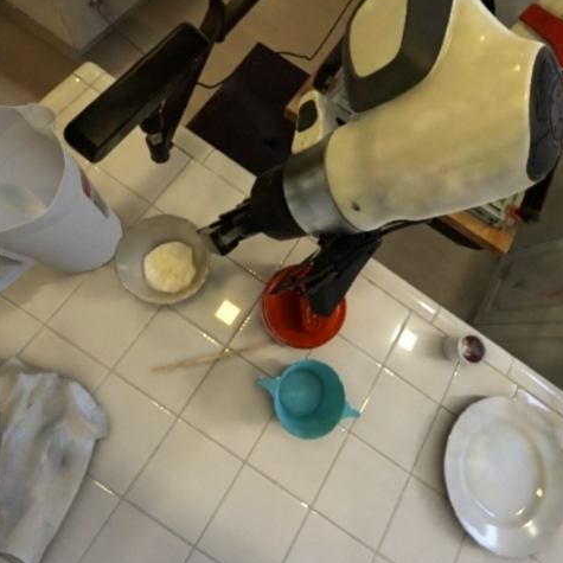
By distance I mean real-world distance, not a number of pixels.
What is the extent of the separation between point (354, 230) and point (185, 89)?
1.030 ft

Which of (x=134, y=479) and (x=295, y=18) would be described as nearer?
(x=134, y=479)

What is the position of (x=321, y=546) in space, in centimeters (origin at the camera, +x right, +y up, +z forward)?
(5.5, -35.3, 49.0)

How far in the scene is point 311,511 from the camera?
0.494 metres

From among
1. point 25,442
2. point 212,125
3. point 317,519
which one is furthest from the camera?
point 212,125

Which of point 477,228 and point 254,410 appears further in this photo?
point 477,228

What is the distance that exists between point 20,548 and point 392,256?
5.018 ft

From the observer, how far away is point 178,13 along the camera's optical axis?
1.599 meters

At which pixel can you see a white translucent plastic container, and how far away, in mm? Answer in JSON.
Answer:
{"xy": [38, 164], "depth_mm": 392}

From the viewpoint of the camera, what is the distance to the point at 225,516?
47.4cm

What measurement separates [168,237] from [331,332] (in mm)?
275

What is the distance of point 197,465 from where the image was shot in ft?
1.561

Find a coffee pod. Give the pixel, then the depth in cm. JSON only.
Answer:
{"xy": [462, 346], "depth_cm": 52.3}

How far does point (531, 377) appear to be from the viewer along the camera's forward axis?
586 mm

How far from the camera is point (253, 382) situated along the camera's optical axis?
0.504m

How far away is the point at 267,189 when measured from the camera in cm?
29.9

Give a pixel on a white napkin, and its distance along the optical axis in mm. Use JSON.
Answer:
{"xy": [52, 408], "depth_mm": 430}

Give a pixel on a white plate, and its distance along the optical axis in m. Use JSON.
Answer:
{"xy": [500, 440], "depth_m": 0.552}

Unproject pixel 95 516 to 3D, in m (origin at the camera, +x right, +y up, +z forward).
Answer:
(-0.233, -0.286, 0.447)

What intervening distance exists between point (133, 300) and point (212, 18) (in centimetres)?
41.7

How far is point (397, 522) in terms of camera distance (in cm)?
51.4
